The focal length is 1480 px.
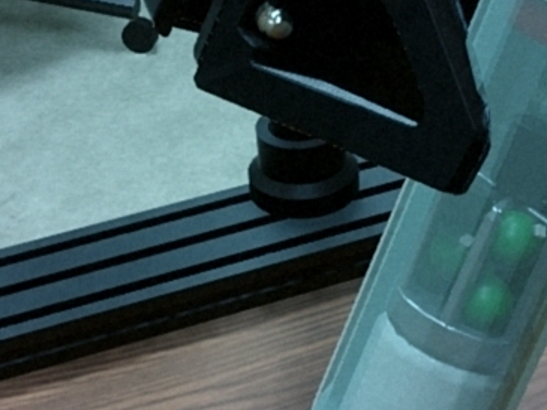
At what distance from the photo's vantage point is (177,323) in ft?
1.96

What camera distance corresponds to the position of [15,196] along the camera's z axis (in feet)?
6.67

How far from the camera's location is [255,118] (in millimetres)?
2157

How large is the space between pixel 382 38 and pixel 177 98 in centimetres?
189.3

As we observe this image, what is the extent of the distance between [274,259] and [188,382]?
0.209 ft

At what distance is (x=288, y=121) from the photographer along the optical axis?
0.31 meters

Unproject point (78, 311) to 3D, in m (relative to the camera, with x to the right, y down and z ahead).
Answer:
(-0.076, 0.042, 0.581)

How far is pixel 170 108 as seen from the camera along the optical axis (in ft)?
7.22

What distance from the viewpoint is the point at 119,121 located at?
2178 millimetres

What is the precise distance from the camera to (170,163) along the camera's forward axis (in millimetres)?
2073

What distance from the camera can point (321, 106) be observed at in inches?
11.84

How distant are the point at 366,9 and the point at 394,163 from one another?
6.9 centimetres

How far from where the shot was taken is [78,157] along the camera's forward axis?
2104 mm

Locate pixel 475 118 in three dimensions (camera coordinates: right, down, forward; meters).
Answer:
(0.037, -0.016, 0.266)

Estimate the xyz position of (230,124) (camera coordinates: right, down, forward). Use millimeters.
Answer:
(-63, -117, 2149)
